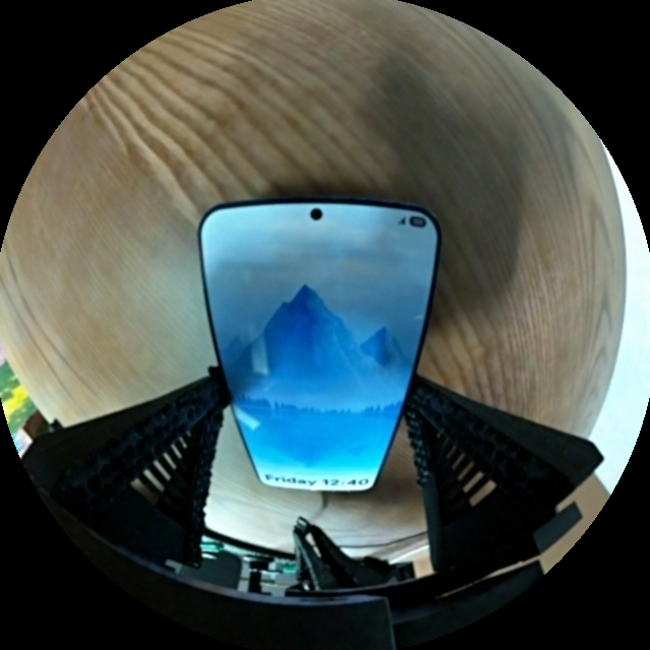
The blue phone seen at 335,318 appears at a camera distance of 2.8 inches.
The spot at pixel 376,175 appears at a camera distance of 3.2 inches.
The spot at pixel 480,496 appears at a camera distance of 9.4 inches.
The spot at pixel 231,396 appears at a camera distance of 3.4 inches.
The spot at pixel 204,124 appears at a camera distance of 2.6 inches.
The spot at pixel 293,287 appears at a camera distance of 2.6 inches.
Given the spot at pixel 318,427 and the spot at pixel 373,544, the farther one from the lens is the spot at pixel 373,544.
